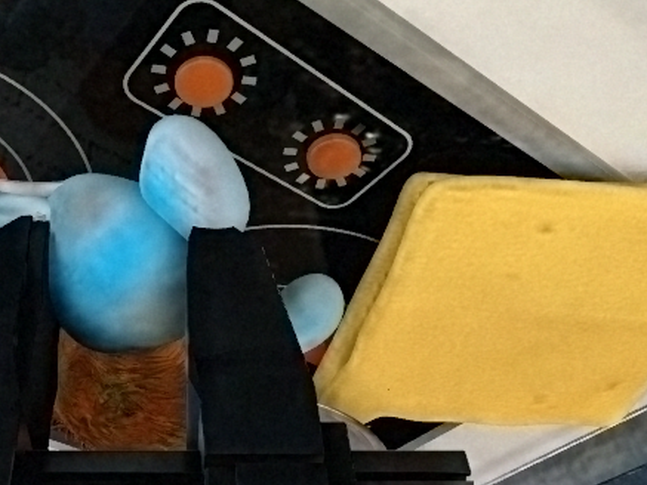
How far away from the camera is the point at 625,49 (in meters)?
0.178

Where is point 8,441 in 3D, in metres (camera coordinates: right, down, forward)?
(-0.041, 0.026, 0.097)

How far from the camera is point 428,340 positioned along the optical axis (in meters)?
0.233

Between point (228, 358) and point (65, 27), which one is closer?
point (228, 358)

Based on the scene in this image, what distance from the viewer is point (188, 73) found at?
157 millimetres

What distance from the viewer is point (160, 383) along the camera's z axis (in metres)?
0.137

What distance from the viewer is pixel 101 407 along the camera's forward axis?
0.444ft

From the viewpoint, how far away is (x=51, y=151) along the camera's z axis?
16.9cm

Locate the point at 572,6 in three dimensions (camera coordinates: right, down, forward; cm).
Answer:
(5.1, -5.0, 16.8)

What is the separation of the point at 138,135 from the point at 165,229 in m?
0.054

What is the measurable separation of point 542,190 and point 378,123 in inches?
1.72

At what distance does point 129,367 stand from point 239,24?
7.2cm

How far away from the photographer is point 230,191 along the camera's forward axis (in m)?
0.124

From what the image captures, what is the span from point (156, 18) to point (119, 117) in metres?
0.027

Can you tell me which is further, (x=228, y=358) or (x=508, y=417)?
(x=508, y=417)

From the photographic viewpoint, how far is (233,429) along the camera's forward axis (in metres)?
0.101
